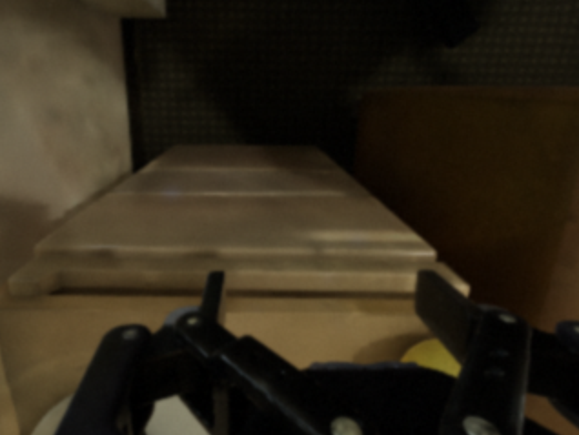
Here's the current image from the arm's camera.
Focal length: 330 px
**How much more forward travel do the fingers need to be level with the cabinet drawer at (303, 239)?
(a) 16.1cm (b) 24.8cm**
a

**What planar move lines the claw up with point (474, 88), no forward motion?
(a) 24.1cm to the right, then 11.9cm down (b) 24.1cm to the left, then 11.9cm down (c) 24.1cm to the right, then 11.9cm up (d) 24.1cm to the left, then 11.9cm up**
c

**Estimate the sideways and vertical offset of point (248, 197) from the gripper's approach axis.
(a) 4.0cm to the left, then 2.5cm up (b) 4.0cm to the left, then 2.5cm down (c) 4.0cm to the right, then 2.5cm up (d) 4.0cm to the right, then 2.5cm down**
b

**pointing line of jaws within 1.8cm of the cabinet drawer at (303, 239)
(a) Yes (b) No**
b

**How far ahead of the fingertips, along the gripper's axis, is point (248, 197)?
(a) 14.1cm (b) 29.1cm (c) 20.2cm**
b

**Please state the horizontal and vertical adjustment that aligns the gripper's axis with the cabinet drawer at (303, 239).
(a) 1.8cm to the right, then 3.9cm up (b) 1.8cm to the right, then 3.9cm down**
b

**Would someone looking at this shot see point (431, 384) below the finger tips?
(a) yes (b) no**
a

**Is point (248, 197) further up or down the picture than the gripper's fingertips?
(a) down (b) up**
b

